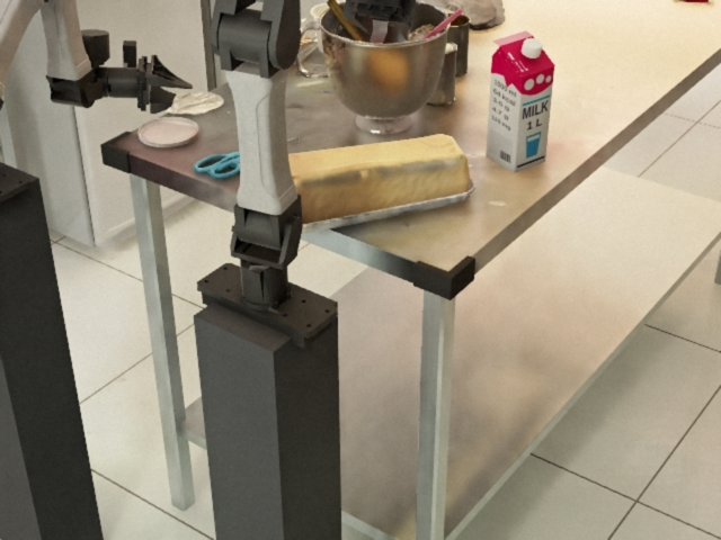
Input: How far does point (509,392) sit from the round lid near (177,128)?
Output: That's roughly 0.90 m.
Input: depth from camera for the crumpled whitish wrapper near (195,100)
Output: About 2.13 m from the camera.
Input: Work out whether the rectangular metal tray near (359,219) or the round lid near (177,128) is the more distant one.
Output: The round lid.
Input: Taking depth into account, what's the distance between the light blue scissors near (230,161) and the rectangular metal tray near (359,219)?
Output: The distance is about 0.29 m.
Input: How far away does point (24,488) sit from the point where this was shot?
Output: 2.14 m, roughly.
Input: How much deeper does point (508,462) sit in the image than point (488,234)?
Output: The gap is 0.50 m.
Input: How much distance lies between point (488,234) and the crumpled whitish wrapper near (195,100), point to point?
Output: About 0.68 m apart.
